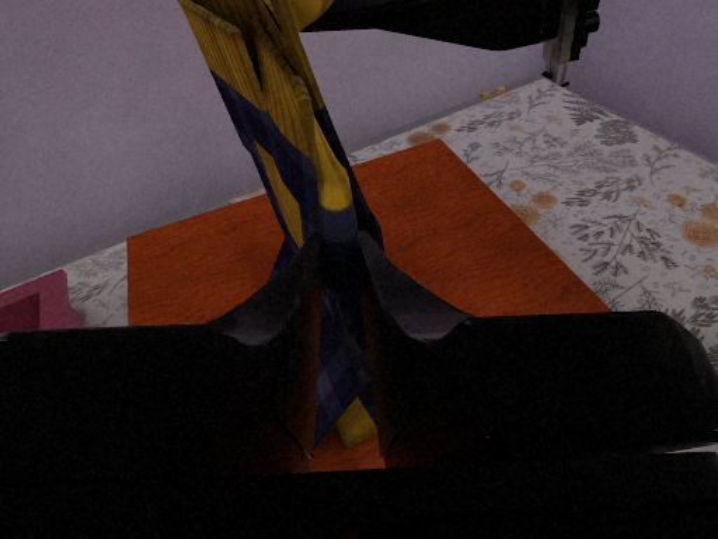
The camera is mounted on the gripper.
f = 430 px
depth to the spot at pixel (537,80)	71 centimetres
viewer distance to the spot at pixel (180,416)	3 centimetres
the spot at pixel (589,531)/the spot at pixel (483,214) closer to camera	The spot at pixel (589,531)
